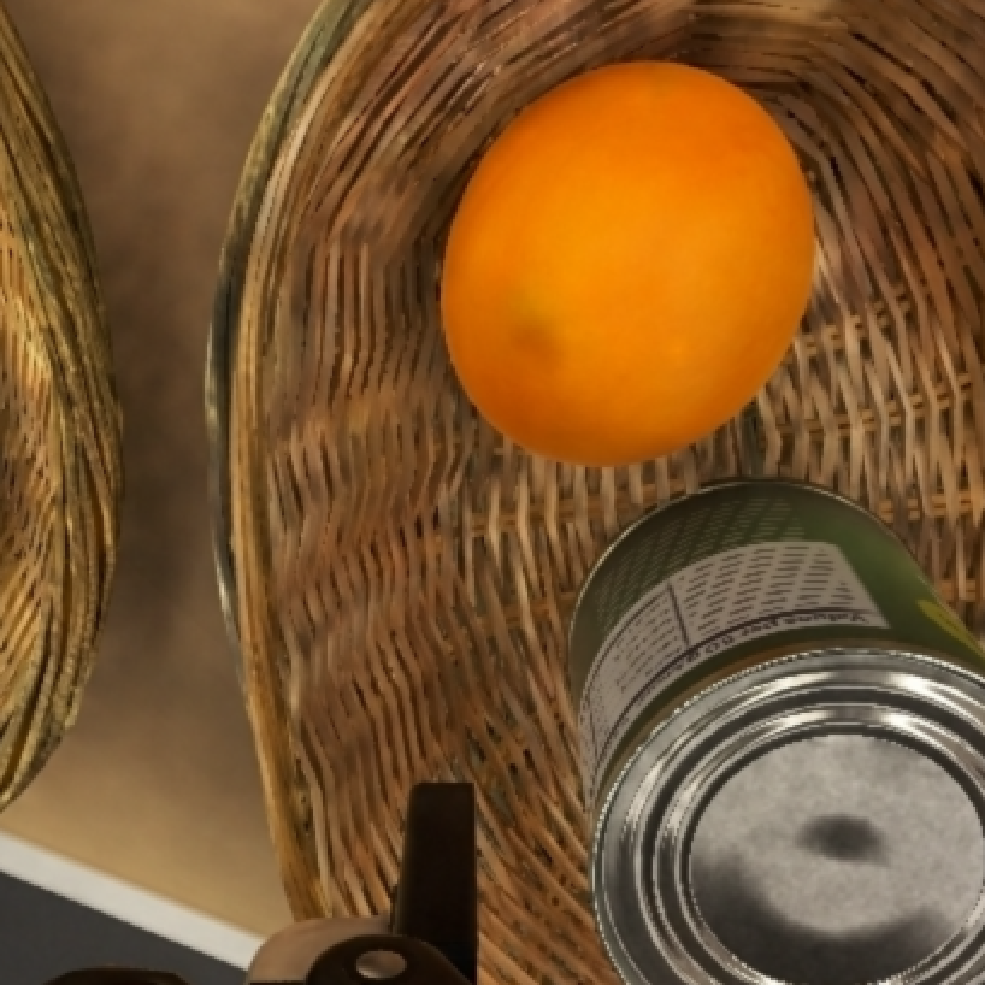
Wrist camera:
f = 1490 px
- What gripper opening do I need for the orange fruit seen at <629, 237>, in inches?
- 2.0 in
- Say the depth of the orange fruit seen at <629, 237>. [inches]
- 7.7 in
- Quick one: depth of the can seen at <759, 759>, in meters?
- 0.198 m
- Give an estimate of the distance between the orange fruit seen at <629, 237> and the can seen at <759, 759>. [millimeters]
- 71 mm
